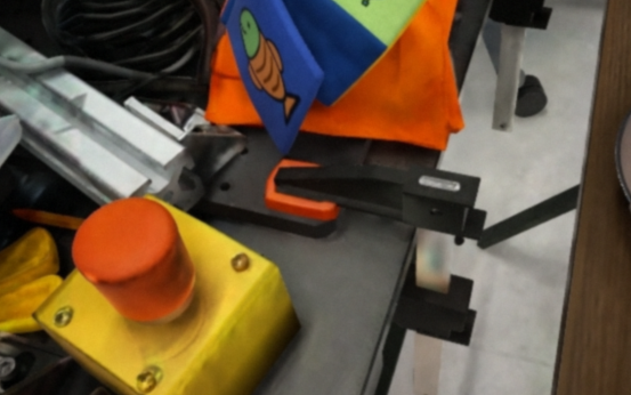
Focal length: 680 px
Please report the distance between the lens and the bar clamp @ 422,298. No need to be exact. ~15 in
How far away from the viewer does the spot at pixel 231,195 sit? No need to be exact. ~14 in
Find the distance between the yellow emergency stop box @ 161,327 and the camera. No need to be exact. ~11 in
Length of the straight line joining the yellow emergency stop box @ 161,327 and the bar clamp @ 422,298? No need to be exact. ~6 in
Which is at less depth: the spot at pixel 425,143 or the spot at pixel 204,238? The spot at pixel 204,238
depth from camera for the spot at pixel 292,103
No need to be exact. ~13 in
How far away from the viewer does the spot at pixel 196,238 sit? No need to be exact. ~11 in
